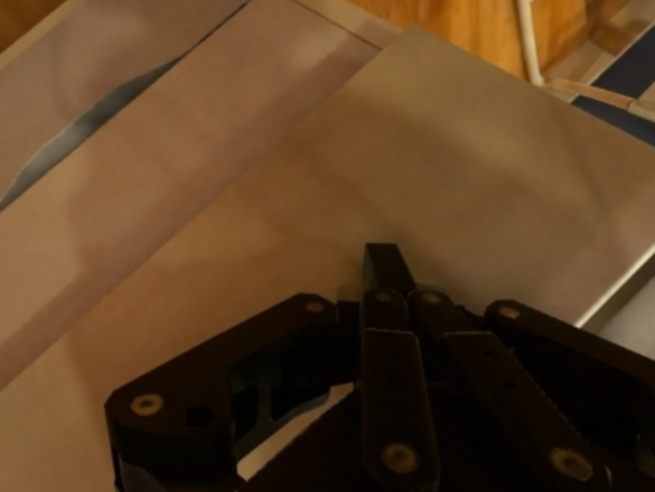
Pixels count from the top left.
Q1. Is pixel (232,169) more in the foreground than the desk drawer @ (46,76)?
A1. yes

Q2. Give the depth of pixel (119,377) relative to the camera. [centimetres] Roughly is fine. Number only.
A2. 19

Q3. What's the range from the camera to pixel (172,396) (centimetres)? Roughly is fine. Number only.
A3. 9

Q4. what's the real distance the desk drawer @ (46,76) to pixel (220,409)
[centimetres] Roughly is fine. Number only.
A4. 37

